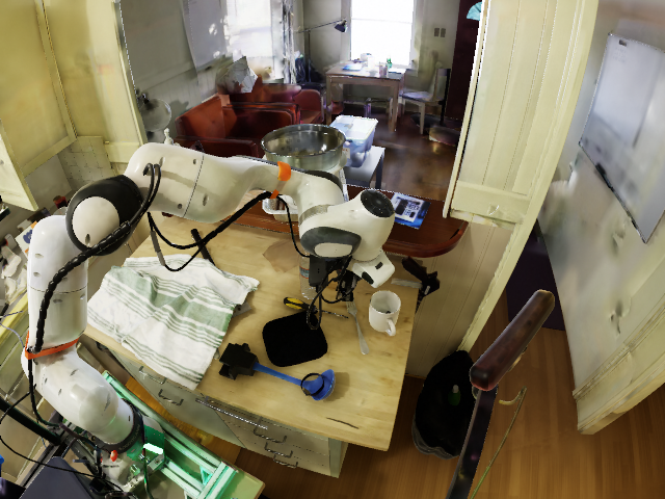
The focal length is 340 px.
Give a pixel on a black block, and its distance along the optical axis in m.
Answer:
[244,365], 0.797 m

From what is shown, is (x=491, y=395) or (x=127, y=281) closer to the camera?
(x=491, y=395)

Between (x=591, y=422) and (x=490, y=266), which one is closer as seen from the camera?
(x=490, y=266)

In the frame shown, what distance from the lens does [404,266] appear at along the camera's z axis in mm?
1003

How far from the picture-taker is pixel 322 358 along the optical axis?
0.868m

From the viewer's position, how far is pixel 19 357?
3.083 ft

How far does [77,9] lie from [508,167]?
1.712m

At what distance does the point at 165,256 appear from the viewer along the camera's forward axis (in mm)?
1148

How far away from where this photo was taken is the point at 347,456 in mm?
1441

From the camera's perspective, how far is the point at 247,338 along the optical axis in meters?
0.910

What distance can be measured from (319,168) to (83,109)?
1.218m

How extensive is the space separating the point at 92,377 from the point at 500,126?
1.096 meters

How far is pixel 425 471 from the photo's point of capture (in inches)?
53.71

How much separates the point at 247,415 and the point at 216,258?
546 millimetres

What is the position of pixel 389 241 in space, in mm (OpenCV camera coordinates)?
(165, -23, 980)

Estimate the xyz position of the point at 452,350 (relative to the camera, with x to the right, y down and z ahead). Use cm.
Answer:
(58.5, 49.4, 153.2)

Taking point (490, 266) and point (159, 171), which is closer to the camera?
point (159, 171)

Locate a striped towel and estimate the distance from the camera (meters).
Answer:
(167, 308), 0.946 meters

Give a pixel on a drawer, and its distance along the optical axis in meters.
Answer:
[312,454], 1.051 meters

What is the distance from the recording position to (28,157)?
1051mm

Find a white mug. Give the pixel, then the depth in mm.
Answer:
(375, 312), 866 mm
